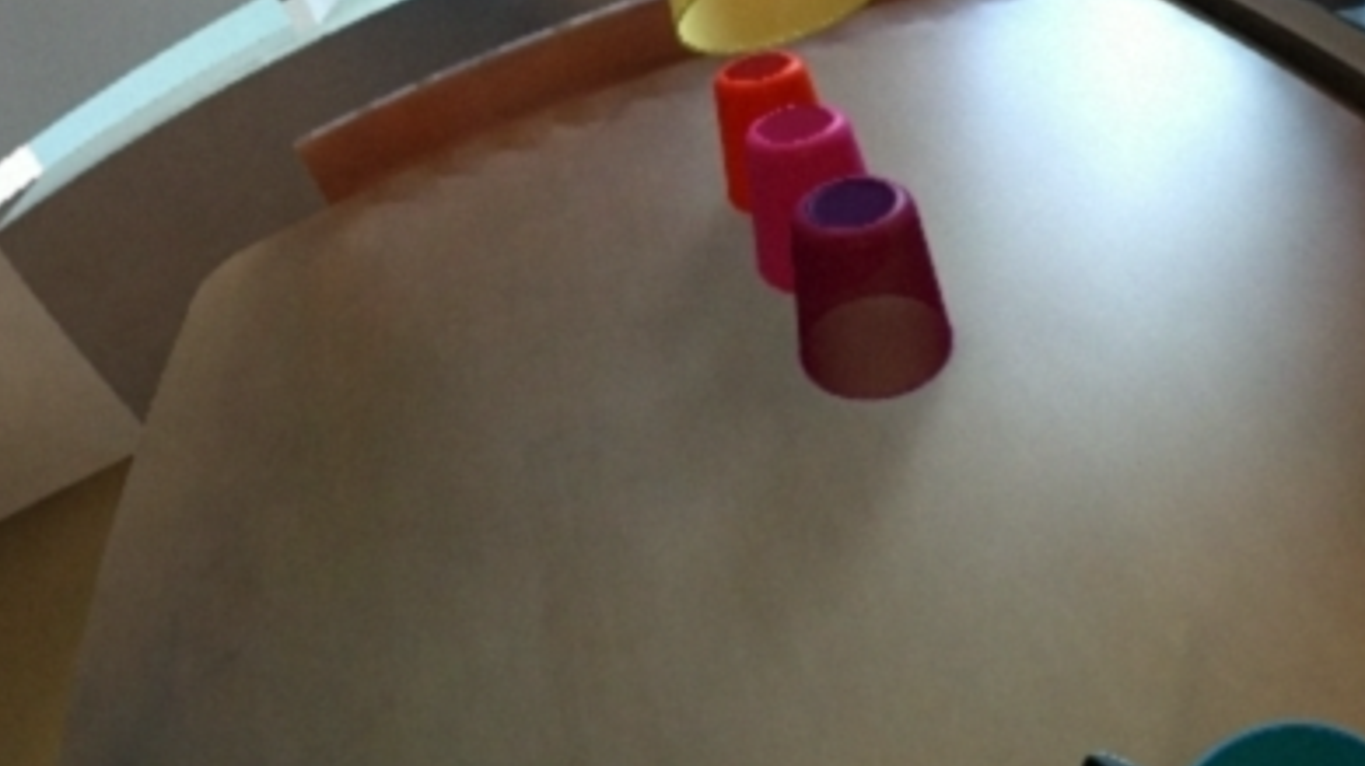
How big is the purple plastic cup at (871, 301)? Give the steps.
Physical span ≈ 10.1 cm
Endpoints: (862, 175), (879, 397)
Span in pixels = √((879 - 862)² + (397 - 175)²) = 223 px
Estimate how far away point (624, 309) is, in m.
0.490
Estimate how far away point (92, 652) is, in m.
0.416
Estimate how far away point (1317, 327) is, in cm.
36.1
